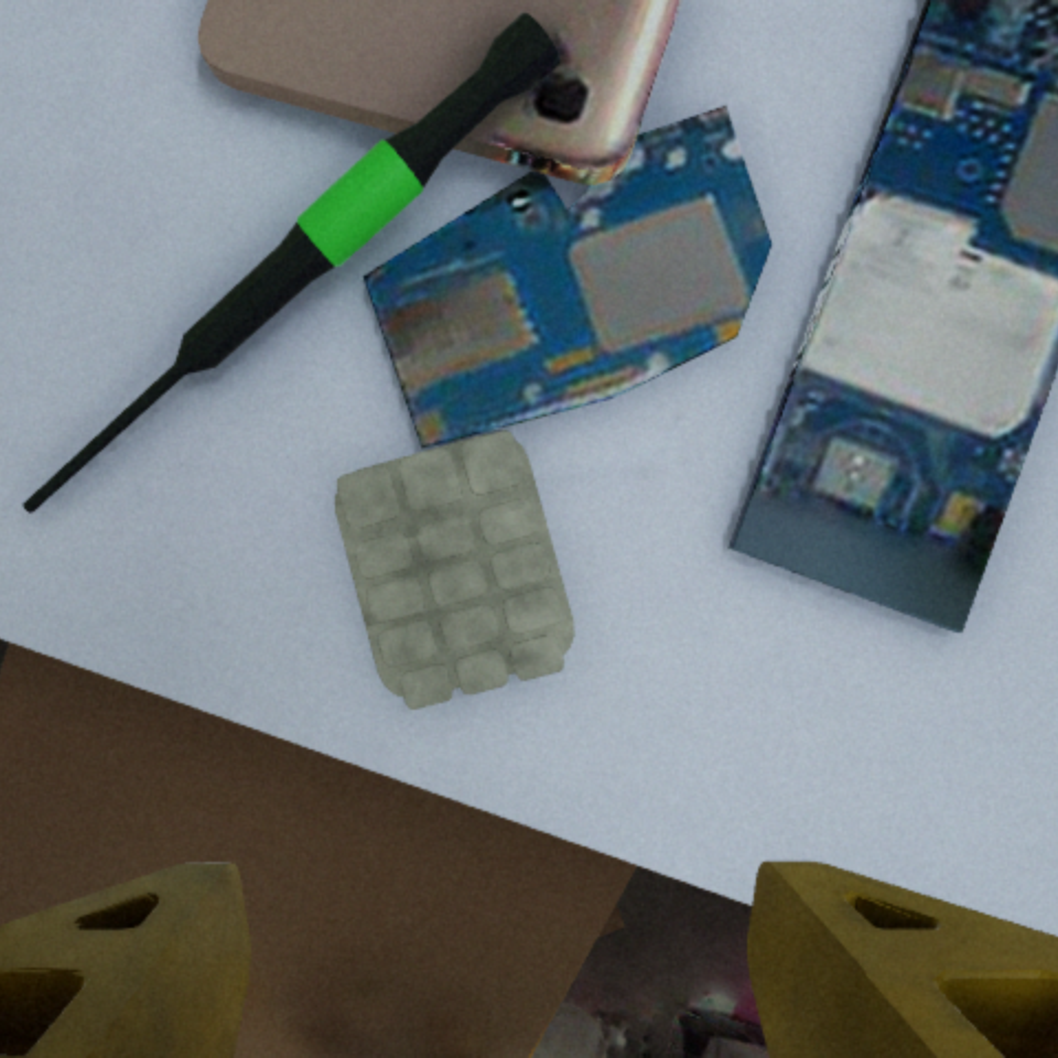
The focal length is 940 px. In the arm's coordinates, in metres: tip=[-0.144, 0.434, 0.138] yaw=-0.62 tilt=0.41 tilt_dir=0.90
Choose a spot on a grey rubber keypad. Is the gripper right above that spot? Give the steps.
Grey rubber keypad: pixel (492, 571)
Spot straight below the gripper: (474, 703)
Error right in the image ≈ 0.004 m
Error up in the image ≈ 0.026 m
Image right, in the arm's axes = (cos(yaw), sin(yaw)) = (cos(-0.62), sin(-0.62)) = (0.814, -0.581)
Image up, in the arm's axes = (-sin(yaw), cos(yaw)) = (0.581, 0.814)
Move = error right × image right + error up × image up = 0.004 × (0.814, -0.581) + 0.026 × (0.581, 0.814) = (0.018, 0.019) m
Goal = tip + move = (-0.144, 0.434) + (0.018, 0.019) = (-0.126, 0.453) m
Length of the move = √(0.018² + 0.019²) = 0.026 m
Lined up (within 0.02 m)? 0.026 ≥ 0.02, so no
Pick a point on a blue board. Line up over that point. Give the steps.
Blue board: pixel (638, 256)
Spot straight below the gripper: (474, 703)
Error right in the image ≈ 0.034 m
Error up in the image ≈ 0.087 m
Image right, in the arm's axes = (cos(yaw), sin(yaw)) = (cos(-0.62), sin(-0.62)) = (0.814, -0.581)
Image up, in the arm's axes = (-sin(yaw), cos(yaw)) = (0.581, 0.814)
Move = error right × image right + error up × image up = 0.034 × (0.814, -0.581) + 0.087 × (0.581, 0.814) = (0.078, 0.051) m
Goal = tip + move = (-0.144, 0.434) + (0.078, 0.051) = (-0.066, 0.485) m
Length of the move = √(0.078² + 0.051²) = 0.093 m
Lined up before moving (within 0.02 m)? 0.093 ≥ 0.02, so no
